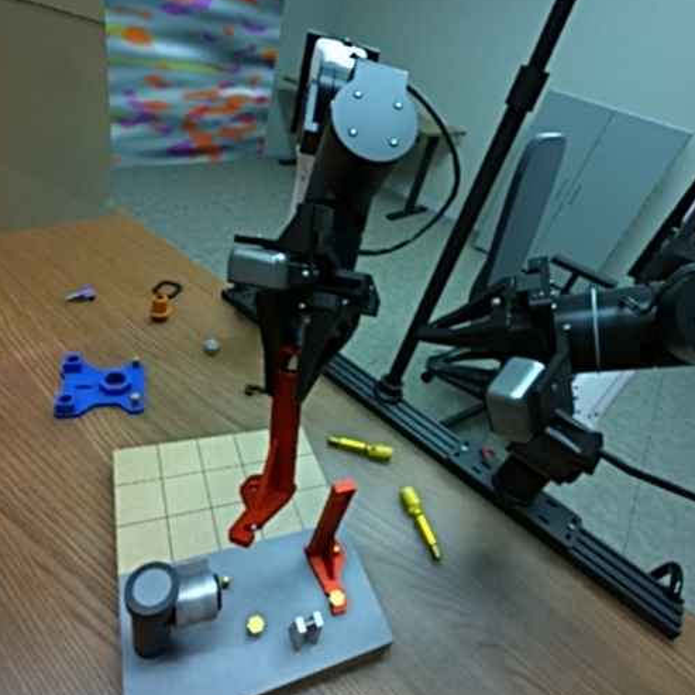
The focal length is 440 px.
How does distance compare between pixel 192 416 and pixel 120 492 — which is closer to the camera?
pixel 120 492

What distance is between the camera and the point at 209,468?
557 mm

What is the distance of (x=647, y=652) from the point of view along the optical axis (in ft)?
1.862

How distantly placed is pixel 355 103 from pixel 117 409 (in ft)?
1.793

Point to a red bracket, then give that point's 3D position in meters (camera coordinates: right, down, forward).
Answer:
[272,482], at (-0.063, 0.112, 0.363)

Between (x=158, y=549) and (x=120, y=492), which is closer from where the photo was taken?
(x=158, y=549)

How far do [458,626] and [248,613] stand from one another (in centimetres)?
25.1

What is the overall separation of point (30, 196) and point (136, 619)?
0.937m

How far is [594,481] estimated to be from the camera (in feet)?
6.250

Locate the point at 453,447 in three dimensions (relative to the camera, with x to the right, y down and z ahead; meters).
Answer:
(0.169, 0.163, 0.730)

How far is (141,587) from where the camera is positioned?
0.338 meters

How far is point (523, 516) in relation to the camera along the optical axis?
2.120 ft

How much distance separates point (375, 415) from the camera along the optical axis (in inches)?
30.11

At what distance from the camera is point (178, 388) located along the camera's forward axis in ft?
2.284

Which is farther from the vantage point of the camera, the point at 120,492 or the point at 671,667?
the point at 671,667

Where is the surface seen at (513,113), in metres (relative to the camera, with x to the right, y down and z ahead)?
(0.191, -0.271, 0.529)

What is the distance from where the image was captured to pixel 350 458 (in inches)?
26.75

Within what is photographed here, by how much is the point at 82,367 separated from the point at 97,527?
0.901 feet
